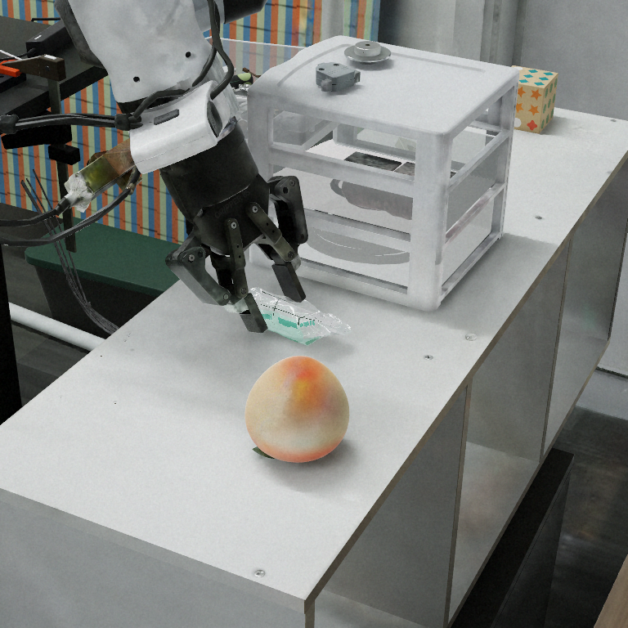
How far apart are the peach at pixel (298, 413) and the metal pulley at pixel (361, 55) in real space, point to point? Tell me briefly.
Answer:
They're about 0.42 metres apart.
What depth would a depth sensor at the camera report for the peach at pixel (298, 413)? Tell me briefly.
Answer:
The peach at pixel (298, 413) sits about 0.88 metres away.
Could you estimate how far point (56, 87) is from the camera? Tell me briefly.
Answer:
Approximately 1.51 metres.
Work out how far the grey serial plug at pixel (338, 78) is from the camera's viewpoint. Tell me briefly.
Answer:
That's 1.09 metres.
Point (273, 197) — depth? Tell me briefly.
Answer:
Looks like 1.06 metres.
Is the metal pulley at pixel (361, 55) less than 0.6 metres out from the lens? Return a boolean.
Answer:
false
